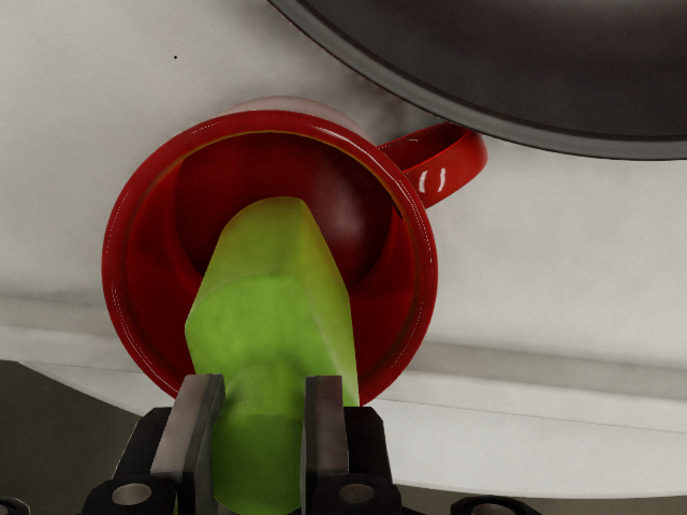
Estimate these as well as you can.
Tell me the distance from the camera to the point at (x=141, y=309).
23.9cm.

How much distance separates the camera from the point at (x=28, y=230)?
30.2cm.

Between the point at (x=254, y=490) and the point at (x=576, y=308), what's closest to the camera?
The point at (x=254, y=490).

